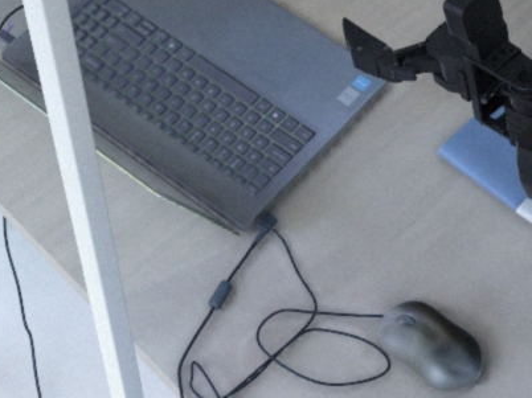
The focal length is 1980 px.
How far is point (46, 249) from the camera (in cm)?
211.1
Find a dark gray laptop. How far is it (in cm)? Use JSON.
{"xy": [248, 65], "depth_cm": 220.2}
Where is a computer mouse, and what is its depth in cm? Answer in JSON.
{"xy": [413, 329], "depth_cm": 199.9}
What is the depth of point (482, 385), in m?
1.996
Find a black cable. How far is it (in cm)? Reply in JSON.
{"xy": [215, 300], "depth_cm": 204.9}
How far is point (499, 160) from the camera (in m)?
2.126
